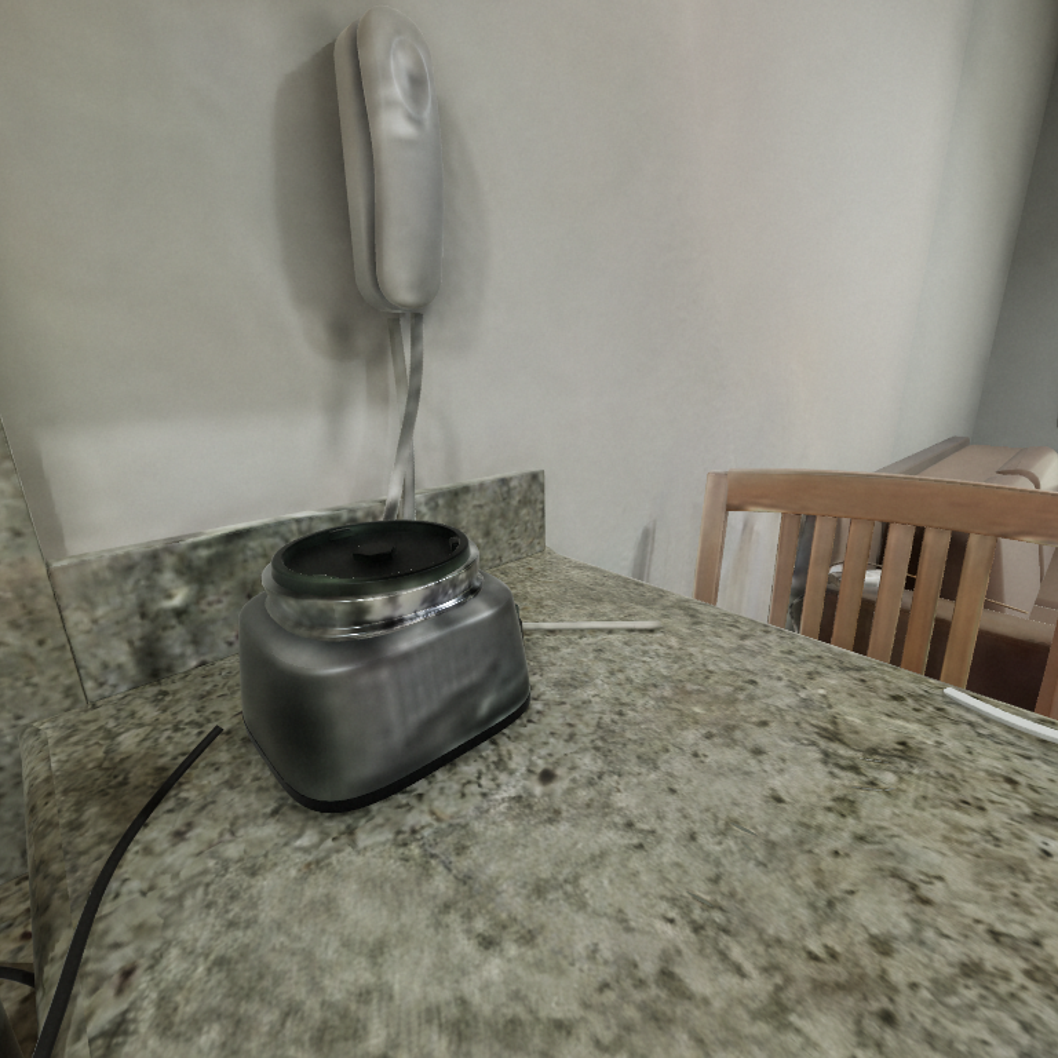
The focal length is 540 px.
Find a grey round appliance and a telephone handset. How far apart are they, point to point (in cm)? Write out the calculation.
Grey round appliance: pixel (407, 672), depth ≈ 29.3 cm
Telephone handset: pixel (386, 64), depth ≈ 39.8 cm
Offset in the image plane ≈ 42.4 cm
Depth offset = 39.8 - 29.3 = 10.5 cm
Total distance = √(offset in the image plane² + depth offset²) = √(42.4² + 10.5²) = 43.7 cm
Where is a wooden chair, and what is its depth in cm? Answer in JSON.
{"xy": [773, 489], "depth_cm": 79.6}
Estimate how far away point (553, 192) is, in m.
0.604
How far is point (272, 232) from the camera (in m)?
0.422
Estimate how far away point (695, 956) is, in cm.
21.9
